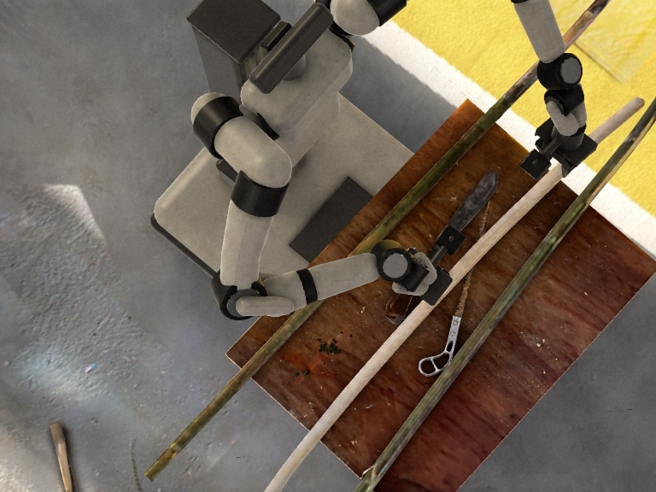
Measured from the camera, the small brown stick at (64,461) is 504 centimetres away.
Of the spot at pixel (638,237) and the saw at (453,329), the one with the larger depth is the spot at pixel (638,237).
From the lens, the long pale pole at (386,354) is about 436 centimetres away.
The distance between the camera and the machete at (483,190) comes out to 445 centimetres.
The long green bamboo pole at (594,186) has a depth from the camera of 442 centimetres.
